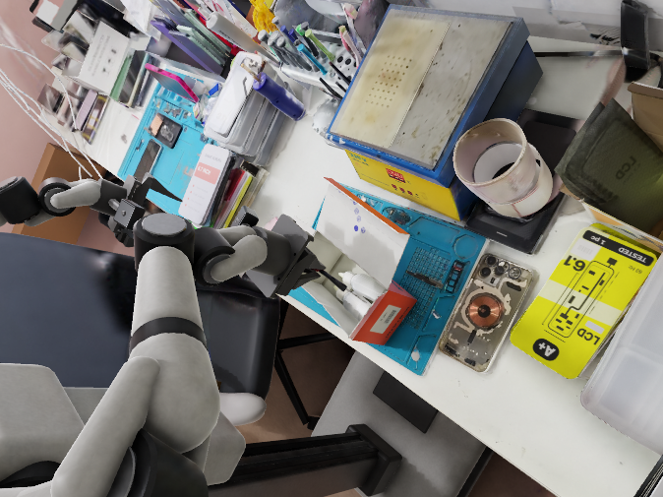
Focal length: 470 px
What's the end-to-end length of the phone housing near column 494, row 278? No need to be exact. Tell me briefly. 0.16 metres or so.
Tell me the distance between the camera and the label roll near column 512, row 207. No need to be exact. Tell me briefly. Its depth is about 0.62 metres.
what is distance of the blue silicone mat near column 430, row 256 to the camera
No need to be exact. Tell me briefly. Roughly 0.75 metres from the viewpoint.
Estimate how far from the lens the dark green packet near column 637, row 167 is. No need to be exact. Tell me briefly. I'd estimate 0.53 metres.
Measure the width of the phone housing near column 494, row 278 from the image. No need to be exact. Tell me briefly. About 0.08 metres, judging by the image.
What's the range from the camera to the phone housing near column 494, row 278? No need to be exact. Tell me briefly. I'd estimate 0.67 metres.
